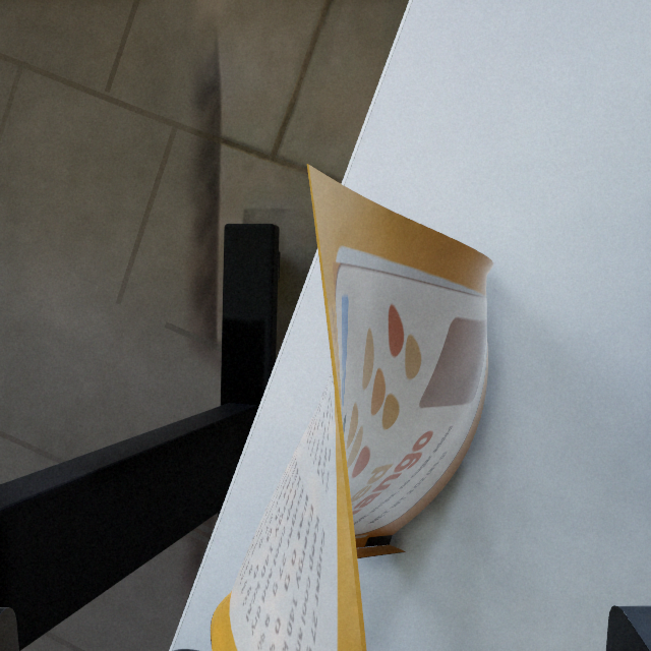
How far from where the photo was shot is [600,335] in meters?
0.296

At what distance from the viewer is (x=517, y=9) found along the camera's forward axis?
0.300 meters

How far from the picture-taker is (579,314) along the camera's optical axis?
298 mm

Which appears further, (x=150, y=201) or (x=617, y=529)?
(x=150, y=201)

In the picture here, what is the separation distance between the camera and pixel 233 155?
1139 mm

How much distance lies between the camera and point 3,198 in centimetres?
126.0

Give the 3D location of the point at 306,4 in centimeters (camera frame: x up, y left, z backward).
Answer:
(49.4, 2.9, -109.6)

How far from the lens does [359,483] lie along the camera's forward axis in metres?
0.239

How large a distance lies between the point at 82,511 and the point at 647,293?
0.494 m

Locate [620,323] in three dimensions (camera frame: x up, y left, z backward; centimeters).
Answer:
(0.1, -12.2, -29.3)

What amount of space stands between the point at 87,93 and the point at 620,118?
1098 mm

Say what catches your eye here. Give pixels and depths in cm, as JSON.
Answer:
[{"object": "dried mango bag", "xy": [401, 422], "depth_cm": 23.2}]

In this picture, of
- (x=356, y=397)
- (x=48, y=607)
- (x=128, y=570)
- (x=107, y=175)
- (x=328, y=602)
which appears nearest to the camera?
(x=328, y=602)

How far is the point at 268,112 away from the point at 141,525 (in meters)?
0.682

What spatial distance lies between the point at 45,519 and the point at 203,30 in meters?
0.858

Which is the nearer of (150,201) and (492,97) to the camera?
(492,97)

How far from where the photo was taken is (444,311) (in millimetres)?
225

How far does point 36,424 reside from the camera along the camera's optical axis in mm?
1260
